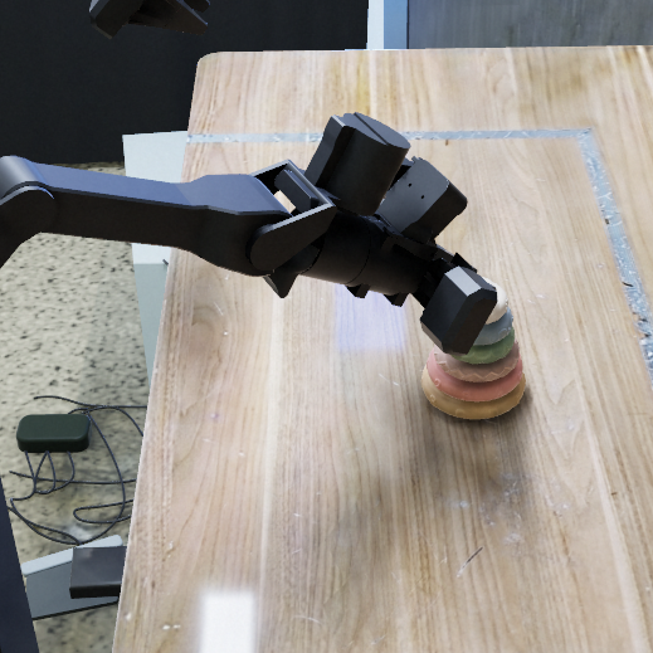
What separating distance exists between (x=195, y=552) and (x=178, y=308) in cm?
32.6

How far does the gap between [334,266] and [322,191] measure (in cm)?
6.3

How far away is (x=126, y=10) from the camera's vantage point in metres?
1.197

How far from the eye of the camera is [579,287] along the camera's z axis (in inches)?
56.31

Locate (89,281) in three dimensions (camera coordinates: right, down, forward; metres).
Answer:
(-0.479, -0.092, 2.937)

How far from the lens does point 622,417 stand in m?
1.277

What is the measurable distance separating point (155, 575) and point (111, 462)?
1.391 meters

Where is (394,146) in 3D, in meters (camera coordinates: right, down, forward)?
(0.051, -0.134, 1.074)

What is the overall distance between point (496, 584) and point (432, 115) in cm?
73.5

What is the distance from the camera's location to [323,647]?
3.556ft

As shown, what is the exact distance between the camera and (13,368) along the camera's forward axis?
2725 mm

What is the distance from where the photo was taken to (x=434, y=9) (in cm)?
309.8

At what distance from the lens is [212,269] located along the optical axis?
146.9cm

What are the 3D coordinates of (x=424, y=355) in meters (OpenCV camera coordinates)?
(0.092, 0.027, 1.352)

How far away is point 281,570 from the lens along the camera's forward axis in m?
1.145

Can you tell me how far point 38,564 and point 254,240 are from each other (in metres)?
1.402

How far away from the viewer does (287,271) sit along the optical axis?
43.57 inches
